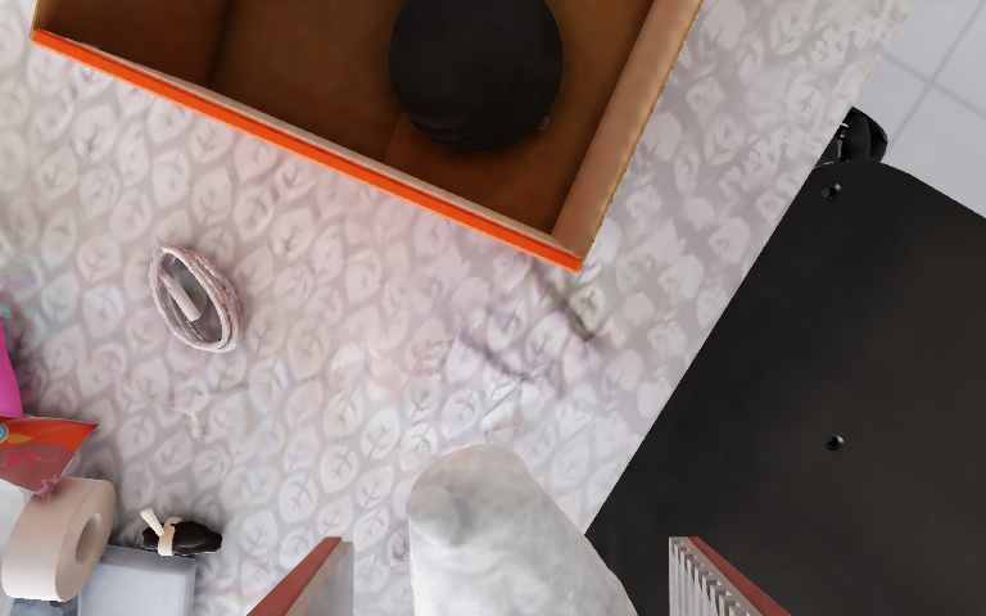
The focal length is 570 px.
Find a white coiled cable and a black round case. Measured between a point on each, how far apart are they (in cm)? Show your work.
White coiled cable: pixel (200, 268), depth ≈ 28.6 cm
Black round case: pixel (494, 54), depth ≈ 23.9 cm
Difference in the image plane ≈ 17.0 cm
Depth difference = 28.6 - 23.9 = 4.7 cm
Total distance = sqrt(difference in the image plane^2 + depth difference^2) = sqrt(17.0^2 + 4.7^2) = 17.6 cm
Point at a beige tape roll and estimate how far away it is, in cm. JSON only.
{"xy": [50, 531], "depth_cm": 27.1}
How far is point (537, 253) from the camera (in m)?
0.186
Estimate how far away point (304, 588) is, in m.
0.102
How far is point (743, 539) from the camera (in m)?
0.437
